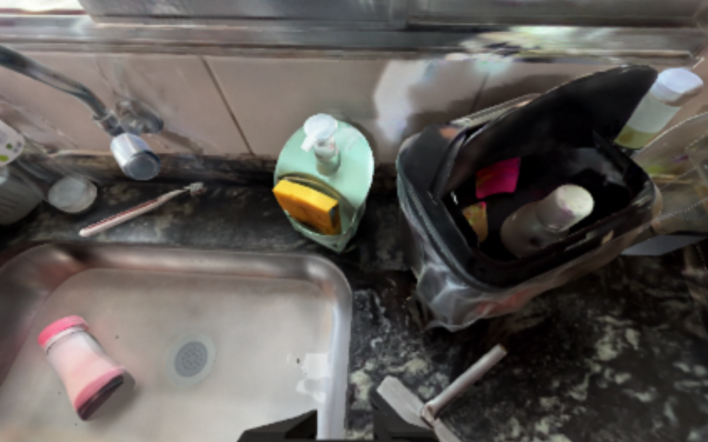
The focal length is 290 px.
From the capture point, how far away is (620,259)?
0.43 metres

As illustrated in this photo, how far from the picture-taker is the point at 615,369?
368 millimetres

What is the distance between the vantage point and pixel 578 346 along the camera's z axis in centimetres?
38.1

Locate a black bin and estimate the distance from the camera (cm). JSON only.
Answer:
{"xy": [580, 140], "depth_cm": 26.9}

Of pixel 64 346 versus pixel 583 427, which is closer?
pixel 583 427

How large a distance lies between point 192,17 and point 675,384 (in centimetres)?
69.7

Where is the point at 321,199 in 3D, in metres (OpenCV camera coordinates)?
(-0.037, -0.024, 0.340)

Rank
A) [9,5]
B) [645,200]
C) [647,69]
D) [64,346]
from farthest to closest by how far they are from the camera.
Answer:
[64,346]
[9,5]
[645,200]
[647,69]

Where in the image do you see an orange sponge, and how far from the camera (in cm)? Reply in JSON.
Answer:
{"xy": [303, 209], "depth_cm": 36.4}

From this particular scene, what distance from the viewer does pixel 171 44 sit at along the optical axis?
12.41 inches

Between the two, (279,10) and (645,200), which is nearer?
(645,200)

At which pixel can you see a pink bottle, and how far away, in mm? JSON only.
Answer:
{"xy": [101, 377], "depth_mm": 445}

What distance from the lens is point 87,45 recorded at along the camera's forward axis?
318 millimetres

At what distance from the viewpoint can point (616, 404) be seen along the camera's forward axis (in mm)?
351

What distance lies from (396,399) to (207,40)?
1.500ft

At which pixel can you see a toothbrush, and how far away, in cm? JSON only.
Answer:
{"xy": [197, 189], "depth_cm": 49.2}

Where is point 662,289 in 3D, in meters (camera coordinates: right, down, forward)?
(0.439, 0.098, 0.411)

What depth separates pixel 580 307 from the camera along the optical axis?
15.85 inches

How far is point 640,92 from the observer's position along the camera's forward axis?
8.88 inches

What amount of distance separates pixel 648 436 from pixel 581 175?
0.32 meters

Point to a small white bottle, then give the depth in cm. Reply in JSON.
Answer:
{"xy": [551, 217], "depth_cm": 25.0}

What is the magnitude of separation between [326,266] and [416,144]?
0.953 feet
